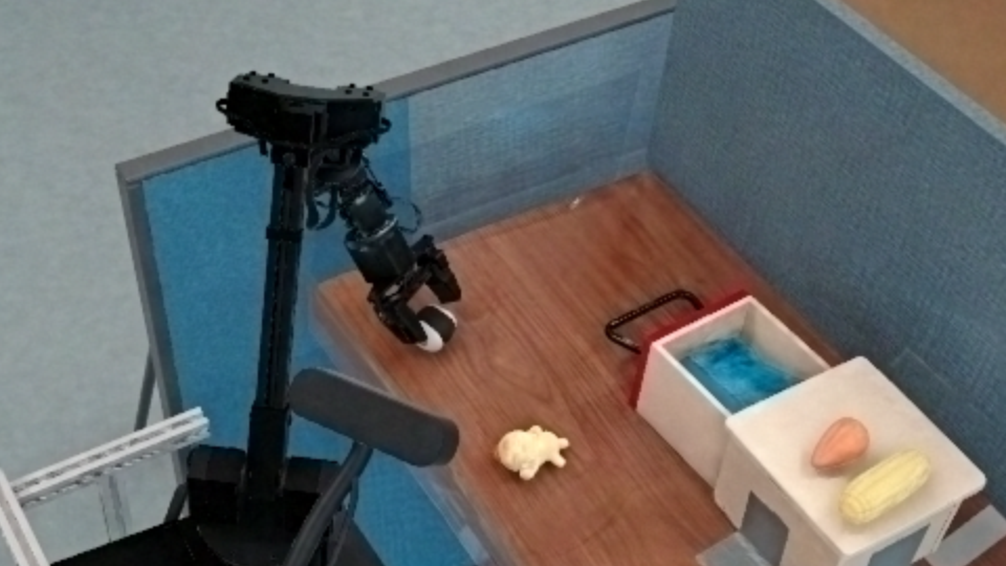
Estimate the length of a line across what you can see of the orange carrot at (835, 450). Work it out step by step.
Real span: about 5.0 cm
Endpoints: (817, 469), (863, 423)
Span in the image = sqrt((863 - 817)^2 + (469 - 423)^2) = 65 px
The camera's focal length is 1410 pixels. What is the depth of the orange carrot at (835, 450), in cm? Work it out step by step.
Distance = focal length * real span / span in the image = 1410 * 5.0 / 65 = 108.5 cm
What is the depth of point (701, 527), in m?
1.169
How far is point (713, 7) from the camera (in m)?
1.308
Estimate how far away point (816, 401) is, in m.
1.138
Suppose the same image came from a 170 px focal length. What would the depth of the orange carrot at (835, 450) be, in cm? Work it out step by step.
Distance = focal length * real span / span in the image = 170 * 5.0 / 65 = 13.1 cm
